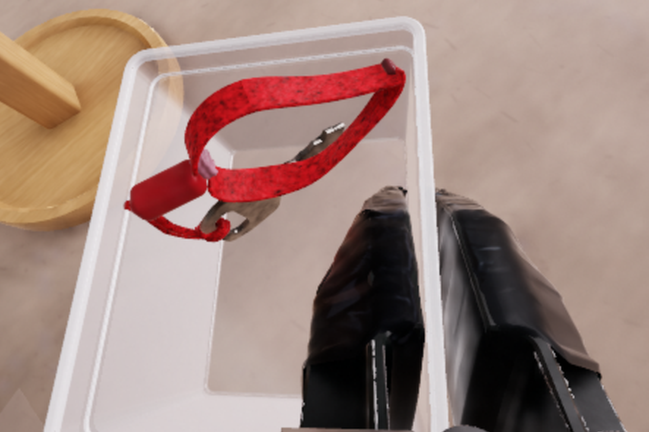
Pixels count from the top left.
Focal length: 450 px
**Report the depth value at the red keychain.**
The red keychain sits 99 mm from the camera.

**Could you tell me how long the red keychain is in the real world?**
A ruler laid along the red keychain would read about 62 mm.

